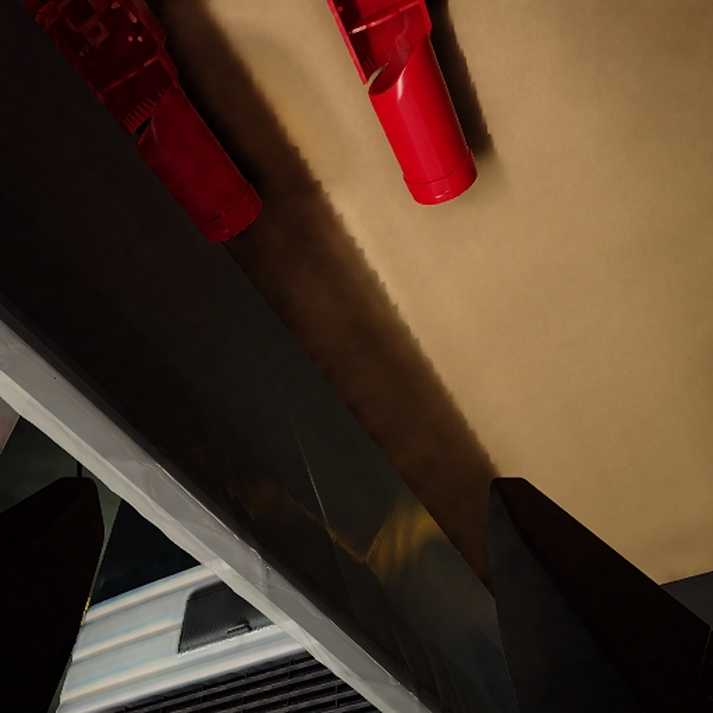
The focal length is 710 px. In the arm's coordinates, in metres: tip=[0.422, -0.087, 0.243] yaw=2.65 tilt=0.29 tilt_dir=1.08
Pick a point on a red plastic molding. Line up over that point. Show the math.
Red plastic molding: pixel (422, 124)
Where the gripper would land: (332, 35)
Offset right in the image ~ 0.031 m
Offset up in the image ~ -0.022 m
Image right, in the arm's axes = (cos(yaw), sin(yaw)) = (cos(2.65), sin(2.65)) = (-0.882, 0.472)
Image up, in the arm's axes = (-sin(yaw), cos(yaw)) = (-0.472, -0.882)
Move = offset right * image right + offset up * image up = 0.031 * (-0.882, 0.472) + (-0.022) * (-0.472, -0.882) = (-0.017, 0.034) m
Target = tip + move = (0.422, -0.087) + (-0.017, 0.034) = (0.405, -0.053) m
Distance to move = sqrt((-0.017)**2 + 0.034**2) = 0.038 m
Lined up to begin with (within 0.02 m)? 0.038 >= 0.02, so no
